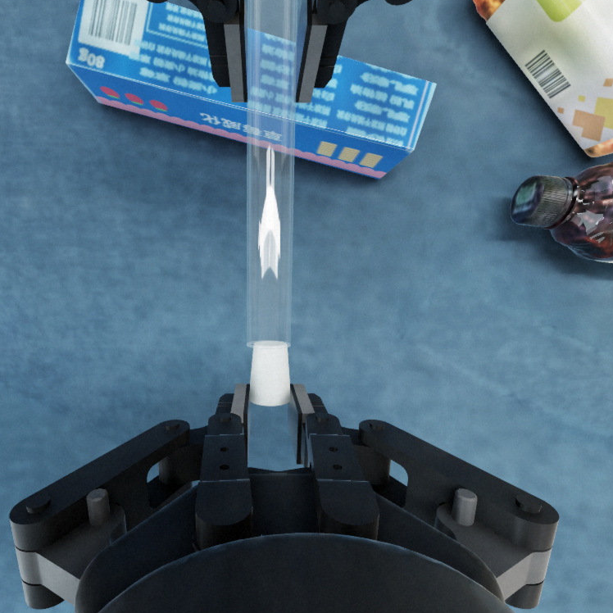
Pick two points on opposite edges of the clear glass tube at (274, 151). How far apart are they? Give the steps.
Actual span ~ 1.9 cm
Endpoints: (247, 151), (294, 152)
Span in the image = sqrt((294 - 247)**2 + (152 - 151)**2) = 47 px
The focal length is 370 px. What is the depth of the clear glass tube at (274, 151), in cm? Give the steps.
Distance = focal length * actual span / span in the image = 370 * 1.9 / 47 = 15.0 cm
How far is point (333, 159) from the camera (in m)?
0.255
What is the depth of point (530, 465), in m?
0.307
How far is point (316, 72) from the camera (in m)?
0.137
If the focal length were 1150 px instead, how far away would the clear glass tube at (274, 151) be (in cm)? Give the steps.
Distance = focal length * actual span / span in the image = 1150 * 1.9 / 47 = 46.5 cm
